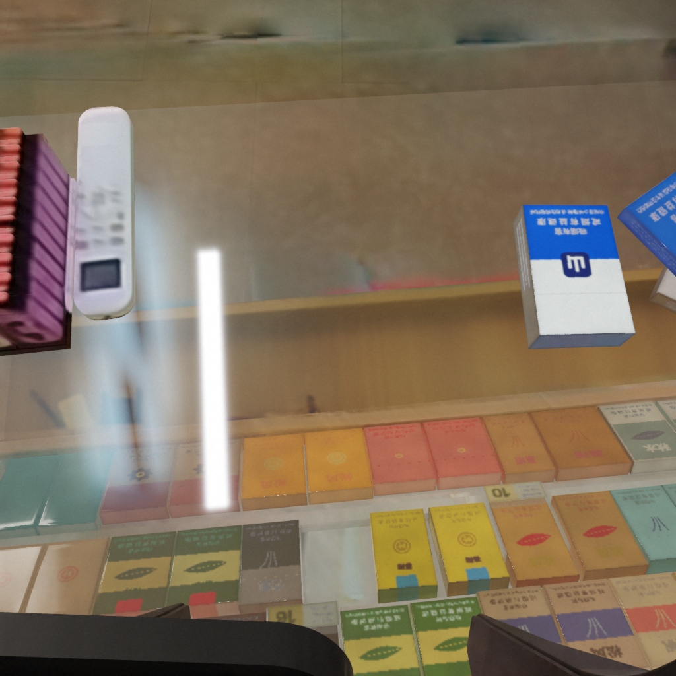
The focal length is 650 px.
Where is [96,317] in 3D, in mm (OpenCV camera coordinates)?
(-141, -12, 380)

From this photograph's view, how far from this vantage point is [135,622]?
3.9 cm

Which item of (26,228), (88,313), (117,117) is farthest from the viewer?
(117,117)

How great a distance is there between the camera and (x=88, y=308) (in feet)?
1.222

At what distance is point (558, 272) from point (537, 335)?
4.1 centimetres

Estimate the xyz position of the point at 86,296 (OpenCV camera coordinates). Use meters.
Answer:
(-0.145, -0.024, 0.374)

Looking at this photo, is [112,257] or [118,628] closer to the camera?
[118,628]

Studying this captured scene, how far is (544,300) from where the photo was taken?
1.214ft

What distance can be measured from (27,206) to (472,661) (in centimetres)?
31.6

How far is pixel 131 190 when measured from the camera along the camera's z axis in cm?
40.8

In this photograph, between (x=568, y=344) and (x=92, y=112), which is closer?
(x=568, y=344)

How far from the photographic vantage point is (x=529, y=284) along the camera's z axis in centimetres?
37.9

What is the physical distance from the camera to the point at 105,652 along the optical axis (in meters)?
0.037

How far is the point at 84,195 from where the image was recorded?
39.7cm

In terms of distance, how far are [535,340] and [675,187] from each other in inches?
5.29

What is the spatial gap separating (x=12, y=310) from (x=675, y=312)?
1.222 feet

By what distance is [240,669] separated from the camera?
37mm
